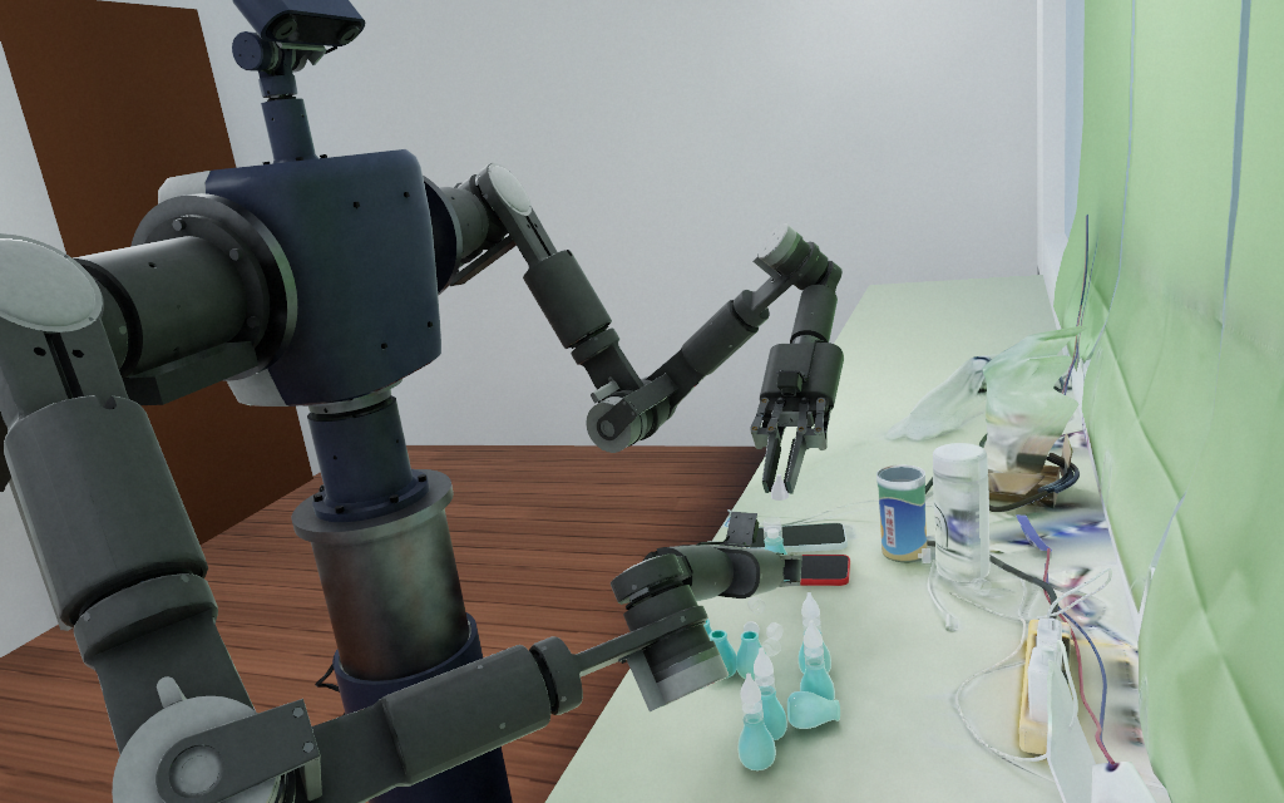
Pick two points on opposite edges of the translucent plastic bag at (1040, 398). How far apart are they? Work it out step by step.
Real span ≈ 13.2 cm
Opposite edges: (986, 394), (1078, 401)
Span in pixels = √((1078 − 986)² + (401 − 394)²) = 92 px
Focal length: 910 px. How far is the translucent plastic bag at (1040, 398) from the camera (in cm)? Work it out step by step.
Distance = focal length × real span ÷ span in pixels = 910 × 13.2 ÷ 92 = 130.6 cm
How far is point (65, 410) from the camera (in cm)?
55.5
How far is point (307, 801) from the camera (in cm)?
56.2
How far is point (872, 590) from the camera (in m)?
1.197
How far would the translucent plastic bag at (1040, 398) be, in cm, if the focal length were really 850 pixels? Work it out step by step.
Distance = focal length × real span ÷ span in pixels = 850 × 13.2 ÷ 92 = 122.0 cm
